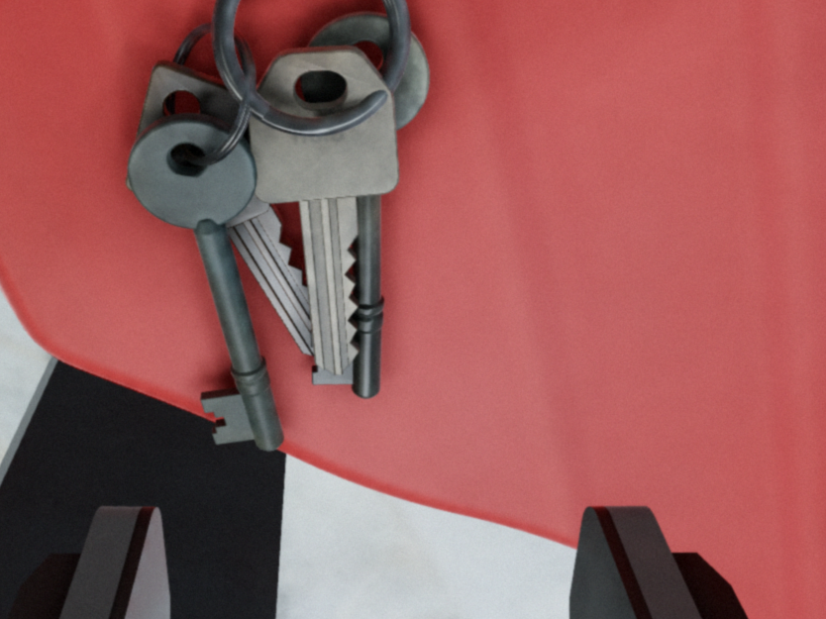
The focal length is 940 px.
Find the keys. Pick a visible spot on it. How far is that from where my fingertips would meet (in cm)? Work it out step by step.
Where the fingertips would meet: pixel (371, 582), depth ≈ 11.4 cm
Keys: pixel (305, 153), depth ≈ 15.3 cm
Forward = object depth − fingertip depth = 15.3 − 11.4 = 3.9 cm
Right of the fingertips ≈ -0.9 cm
Down from the fingertips ≈ -5.7 cm
Straight-line distance = √(forward² + right² + down²) = √(3.9² + (-0.9)² + (-5.7)²) = 7.0 cm
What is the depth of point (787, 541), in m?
0.210
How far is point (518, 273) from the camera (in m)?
0.177
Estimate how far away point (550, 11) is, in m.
0.154
